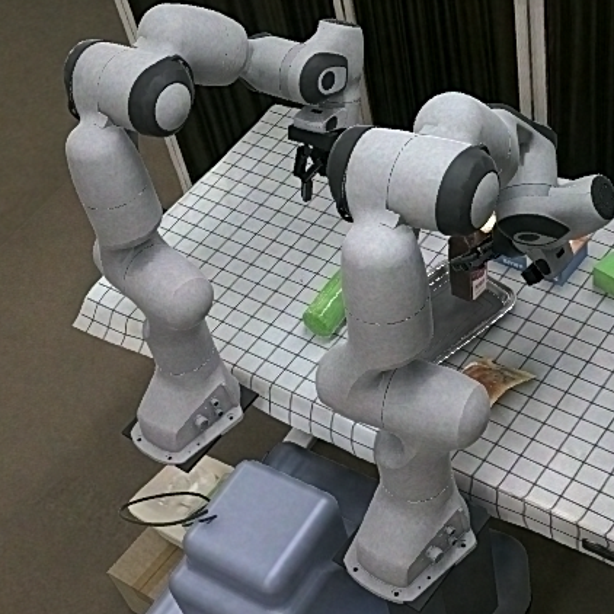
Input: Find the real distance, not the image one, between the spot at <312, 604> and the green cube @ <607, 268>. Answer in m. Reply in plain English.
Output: Around 0.80 metres.
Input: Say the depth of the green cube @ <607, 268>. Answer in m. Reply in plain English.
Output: I'd say 2.01 metres.
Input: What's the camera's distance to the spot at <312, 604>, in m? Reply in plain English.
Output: It's roughly 1.79 metres from the lens.
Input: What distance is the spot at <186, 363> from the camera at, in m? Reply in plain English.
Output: About 1.89 metres.
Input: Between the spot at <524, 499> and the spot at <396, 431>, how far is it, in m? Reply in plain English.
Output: They're about 0.38 metres apart.
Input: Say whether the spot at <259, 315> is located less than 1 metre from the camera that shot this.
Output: no
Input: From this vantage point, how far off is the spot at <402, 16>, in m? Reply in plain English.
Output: That's 2.73 metres.
